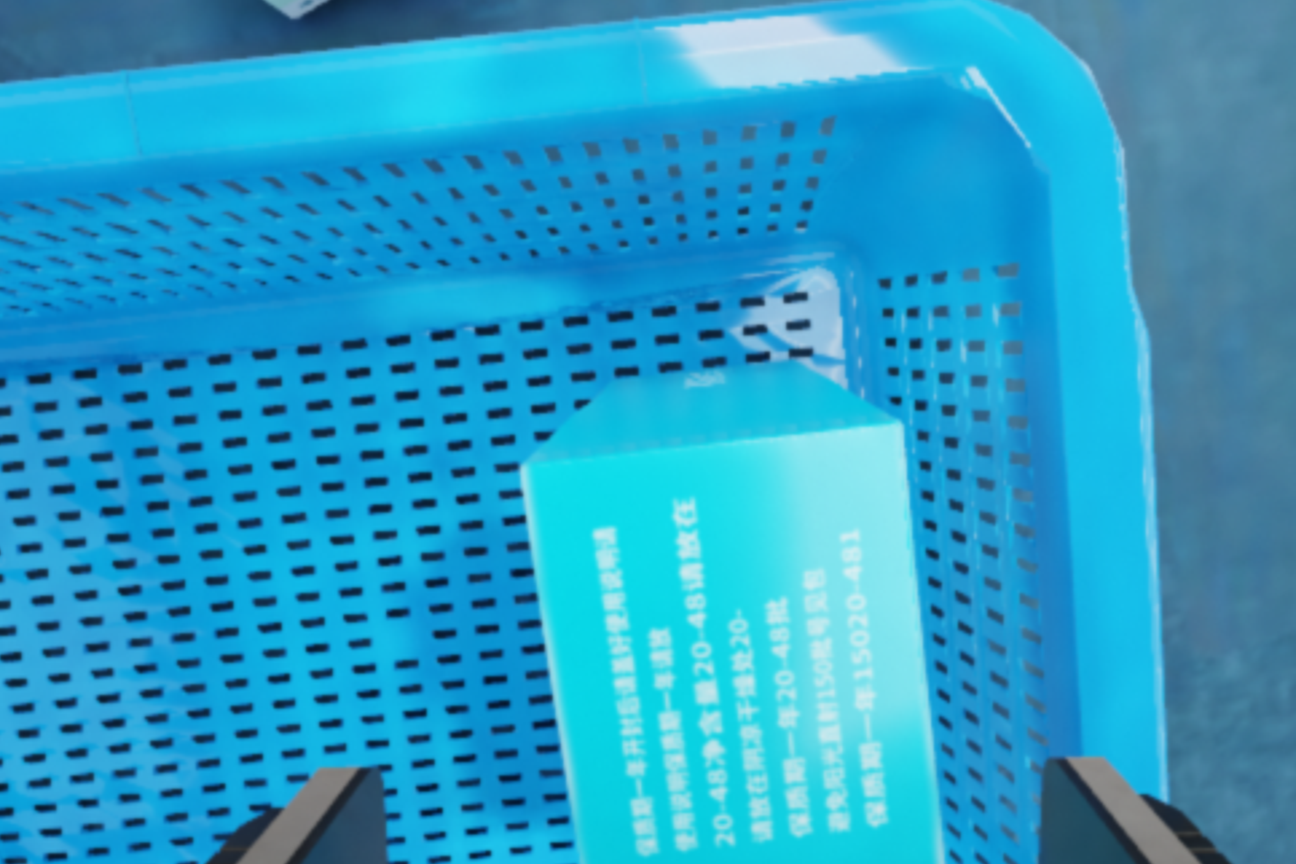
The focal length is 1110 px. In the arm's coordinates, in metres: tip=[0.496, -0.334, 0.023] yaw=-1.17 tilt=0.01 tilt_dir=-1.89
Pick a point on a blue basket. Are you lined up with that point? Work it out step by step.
Blue basket: pixel (972, 103)
Spot straight below the gripper: (715, 798)
Offset right in the picture ≈ 0.049 m
Offset up in the picture ≈ 0.103 m
Picture right, in the arm's axes = (cos(yaw), sin(yaw)) = (cos(-1.17), sin(-1.17)) = (0.390, -0.921)
Picture up, in the arm's axes = (-sin(yaw), cos(yaw)) = (0.921, 0.390)
Move = offset right × picture right + offset up × picture up = 0.049 × (0.390, -0.921) + 0.103 × (0.921, 0.390) = (0.114, -0.005) m
Goal = tip + move = (0.496, -0.334) + (0.114, -0.005) = (0.610, -0.339) m
Distance to move = √(0.114² + (-0.005)²) = 0.114 m
Lined up (within 0.02 m)? 0.114 ≥ 0.02, so no
